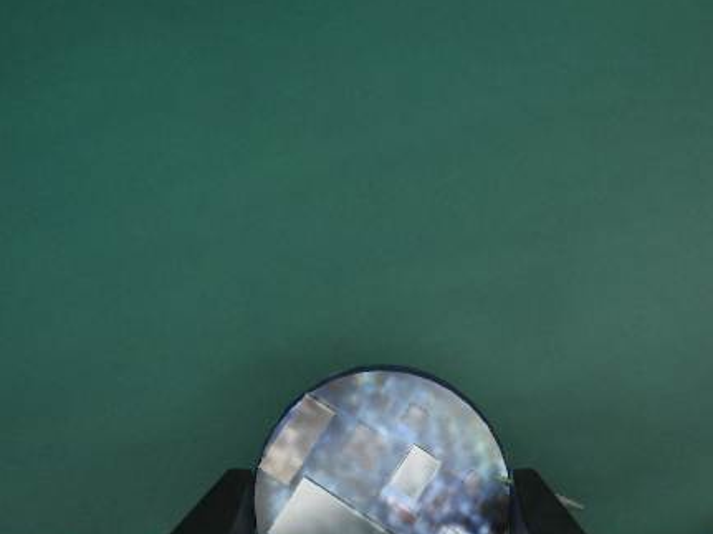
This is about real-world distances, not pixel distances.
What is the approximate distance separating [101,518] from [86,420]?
0.022m

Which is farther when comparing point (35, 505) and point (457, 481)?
point (35, 505)

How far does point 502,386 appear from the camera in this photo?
19.2 cm

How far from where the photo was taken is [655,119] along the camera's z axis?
0.628 ft

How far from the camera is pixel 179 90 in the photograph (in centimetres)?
19.8

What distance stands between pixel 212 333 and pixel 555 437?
0.081 meters

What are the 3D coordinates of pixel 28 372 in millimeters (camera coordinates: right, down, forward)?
(-74, 24, 198)

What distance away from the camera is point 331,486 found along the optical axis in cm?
14.9

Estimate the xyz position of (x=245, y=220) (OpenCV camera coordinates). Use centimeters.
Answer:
(-2.5, -1.1, 19.6)

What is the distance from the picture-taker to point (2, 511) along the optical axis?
0.649ft

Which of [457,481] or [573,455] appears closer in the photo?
[457,481]

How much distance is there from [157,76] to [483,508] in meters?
0.120

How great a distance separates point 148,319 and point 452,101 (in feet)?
0.278

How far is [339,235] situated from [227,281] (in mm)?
28

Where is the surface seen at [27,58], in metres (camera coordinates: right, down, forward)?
(-0.075, -0.047, 0.200)

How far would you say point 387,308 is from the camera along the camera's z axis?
19.4 centimetres

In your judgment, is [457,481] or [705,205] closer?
[457,481]

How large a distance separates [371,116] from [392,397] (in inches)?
2.89

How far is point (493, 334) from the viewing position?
192 millimetres

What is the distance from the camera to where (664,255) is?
191mm

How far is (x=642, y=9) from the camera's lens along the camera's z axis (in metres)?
0.192
